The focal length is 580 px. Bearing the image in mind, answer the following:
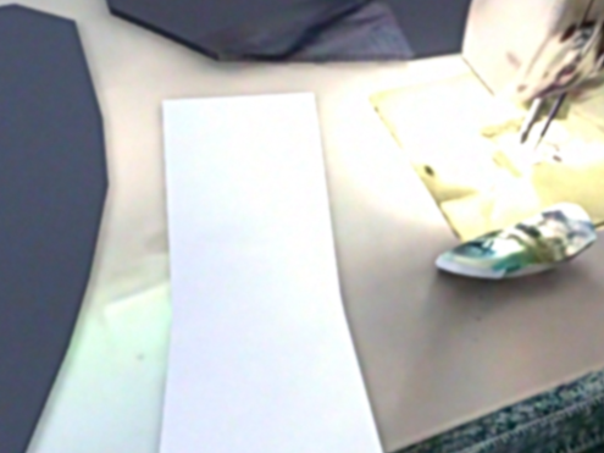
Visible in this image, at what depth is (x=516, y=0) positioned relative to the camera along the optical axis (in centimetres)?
33.4

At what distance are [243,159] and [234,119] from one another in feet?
0.15

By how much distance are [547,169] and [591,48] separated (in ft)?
0.41

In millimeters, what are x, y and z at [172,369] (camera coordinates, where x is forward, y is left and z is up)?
(338, 74, -81)

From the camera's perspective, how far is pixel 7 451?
306mm

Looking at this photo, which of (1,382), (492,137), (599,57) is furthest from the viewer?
(492,137)

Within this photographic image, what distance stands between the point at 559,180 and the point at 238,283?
25.8 cm

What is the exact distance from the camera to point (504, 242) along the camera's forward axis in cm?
38.1

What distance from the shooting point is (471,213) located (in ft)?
1.38

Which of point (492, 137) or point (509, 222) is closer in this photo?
point (509, 222)

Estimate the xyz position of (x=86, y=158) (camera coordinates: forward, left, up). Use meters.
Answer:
(0.429, 0.159, 0.051)

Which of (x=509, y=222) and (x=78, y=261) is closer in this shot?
(x=78, y=261)

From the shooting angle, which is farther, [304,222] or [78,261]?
[304,222]

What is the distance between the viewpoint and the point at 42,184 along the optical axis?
0.41 meters

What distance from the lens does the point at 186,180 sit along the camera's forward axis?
42.3 cm

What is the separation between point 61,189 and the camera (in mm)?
410

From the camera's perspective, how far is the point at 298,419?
1.066 feet

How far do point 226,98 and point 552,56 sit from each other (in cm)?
25.1

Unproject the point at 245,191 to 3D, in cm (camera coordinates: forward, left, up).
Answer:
(42.0, 4.0, 2.6)

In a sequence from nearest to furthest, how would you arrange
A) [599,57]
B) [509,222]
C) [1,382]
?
[1,382] → [599,57] → [509,222]

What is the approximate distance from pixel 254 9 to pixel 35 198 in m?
0.27

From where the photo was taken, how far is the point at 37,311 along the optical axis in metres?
0.35

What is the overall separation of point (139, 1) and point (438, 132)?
30.5cm
